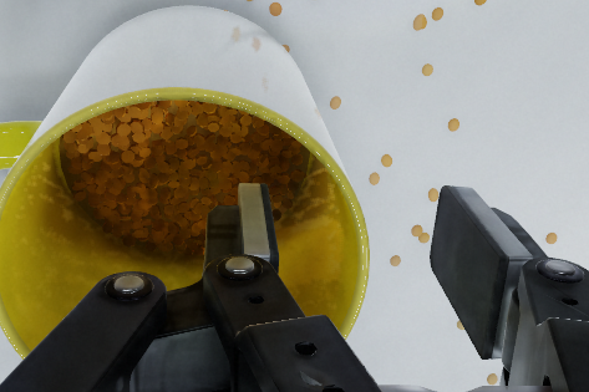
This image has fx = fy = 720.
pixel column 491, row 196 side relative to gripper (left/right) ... Right.
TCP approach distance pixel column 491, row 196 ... 7.9 centimetres.
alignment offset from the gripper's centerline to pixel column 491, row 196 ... Right 6.6 centimetres, then down 3.0 centimetres.
